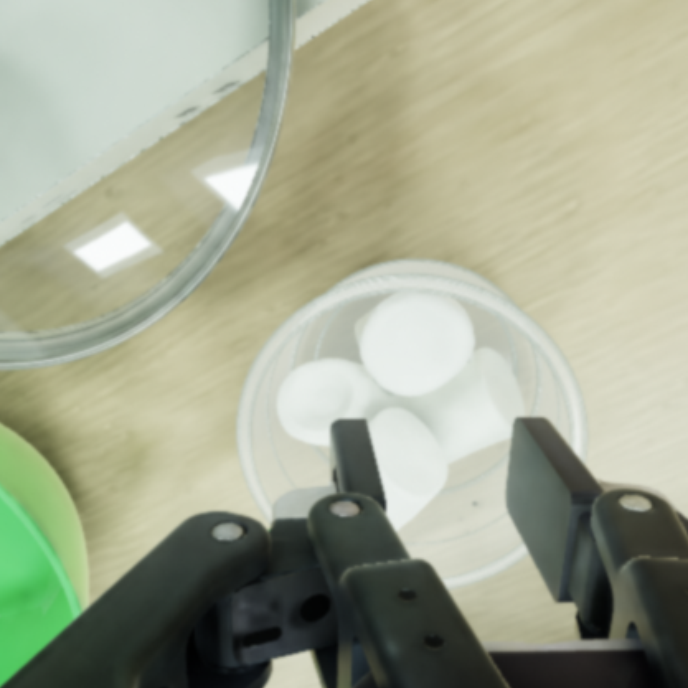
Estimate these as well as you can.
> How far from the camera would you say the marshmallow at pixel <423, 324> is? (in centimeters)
20.3 centimeters.
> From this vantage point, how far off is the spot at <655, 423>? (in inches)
The camera is 10.5 inches from the spot at <655, 423>.
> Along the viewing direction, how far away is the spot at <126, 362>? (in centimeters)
Close to 28.1 centimeters.
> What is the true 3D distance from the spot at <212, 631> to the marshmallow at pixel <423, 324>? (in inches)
Best guess: 4.3 inches.
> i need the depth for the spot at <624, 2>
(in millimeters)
Roughly 233 millimeters.
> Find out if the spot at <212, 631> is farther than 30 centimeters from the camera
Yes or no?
No.
